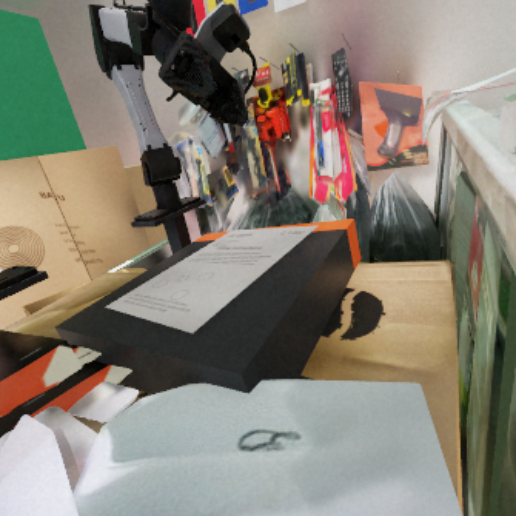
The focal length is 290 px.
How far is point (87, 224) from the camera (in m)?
1.183
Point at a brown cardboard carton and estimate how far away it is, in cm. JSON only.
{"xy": [88, 180], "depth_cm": 118.3}
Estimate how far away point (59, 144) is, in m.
1.091
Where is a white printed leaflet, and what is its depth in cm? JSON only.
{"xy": [214, 270], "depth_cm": 23.0}
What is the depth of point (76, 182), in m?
1.139
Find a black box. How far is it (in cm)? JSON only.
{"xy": [265, 338], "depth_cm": 13.6}
